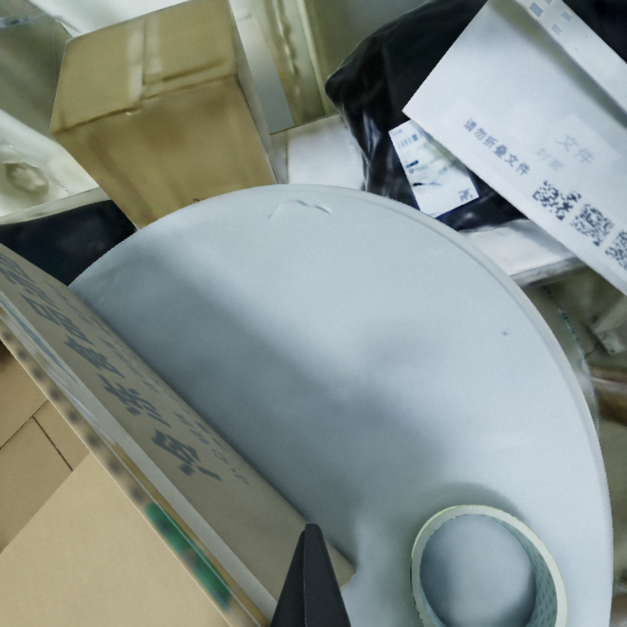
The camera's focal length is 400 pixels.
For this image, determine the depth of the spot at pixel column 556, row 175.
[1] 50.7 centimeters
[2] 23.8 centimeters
[1]
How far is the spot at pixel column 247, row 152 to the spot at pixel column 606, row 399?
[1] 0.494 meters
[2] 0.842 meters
[2]
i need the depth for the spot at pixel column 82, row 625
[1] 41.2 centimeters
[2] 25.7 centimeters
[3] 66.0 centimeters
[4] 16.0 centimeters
[4]
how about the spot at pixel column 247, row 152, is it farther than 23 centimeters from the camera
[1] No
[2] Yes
[2]
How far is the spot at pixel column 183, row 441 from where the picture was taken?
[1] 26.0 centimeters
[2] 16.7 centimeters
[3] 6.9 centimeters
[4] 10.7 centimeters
[1]
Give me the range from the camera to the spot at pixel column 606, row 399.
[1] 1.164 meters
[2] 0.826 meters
[2]
